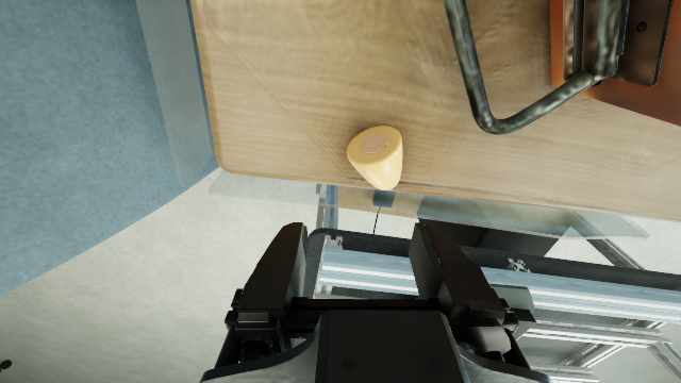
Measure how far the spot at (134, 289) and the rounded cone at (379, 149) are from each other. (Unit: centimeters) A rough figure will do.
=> 178 cm
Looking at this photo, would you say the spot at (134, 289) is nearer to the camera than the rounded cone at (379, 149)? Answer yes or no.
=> no
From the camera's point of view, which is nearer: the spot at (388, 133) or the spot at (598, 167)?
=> the spot at (388, 133)
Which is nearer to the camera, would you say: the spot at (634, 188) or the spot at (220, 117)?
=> the spot at (220, 117)
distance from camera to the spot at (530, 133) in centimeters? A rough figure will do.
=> 18 cm
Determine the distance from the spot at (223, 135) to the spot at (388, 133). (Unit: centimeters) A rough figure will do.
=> 12 cm
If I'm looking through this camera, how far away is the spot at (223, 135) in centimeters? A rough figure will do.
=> 18 cm
